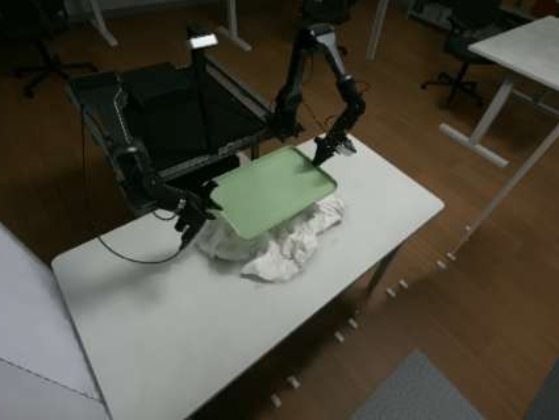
How far away from the viewer does the green tray at (257, 198) sit? -> about 0.966 m
How far away from the viewer does the point at (208, 273) sit? -> about 0.933 m
How far away from the viewer does the point at (146, 177) sit? -> about 0.680 m
